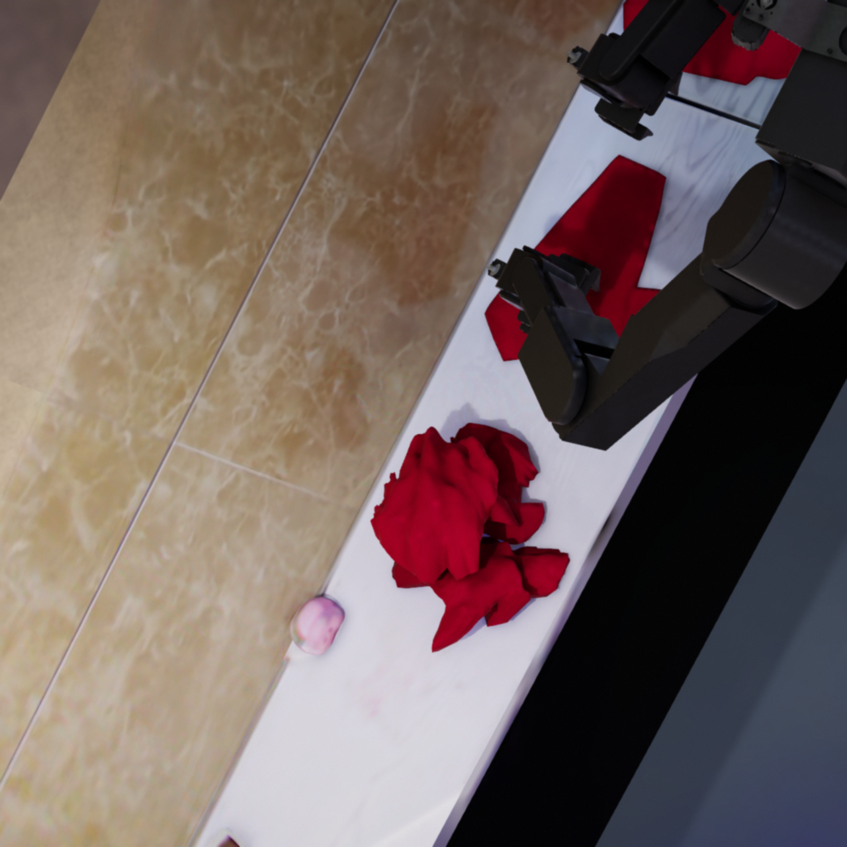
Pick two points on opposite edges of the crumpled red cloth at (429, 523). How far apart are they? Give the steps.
Real size ≈ 19.6 cm
Edges: (416, 576), (450, 442)
Apparent size = √((450 - 416)² + (576 - 442)²) = 138 px
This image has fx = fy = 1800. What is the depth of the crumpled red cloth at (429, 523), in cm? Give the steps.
Depth = focal length × real size / apparent size = 1800 × 19.6 / 138 = 255.7 cm
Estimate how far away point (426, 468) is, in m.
2.490
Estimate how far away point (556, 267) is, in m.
2.325
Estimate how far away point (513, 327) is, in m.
2.621
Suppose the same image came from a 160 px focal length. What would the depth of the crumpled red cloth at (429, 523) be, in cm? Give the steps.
Depth = focal length × real size / apparent size = 160 × 19.6 / 138 = 22.7 cm
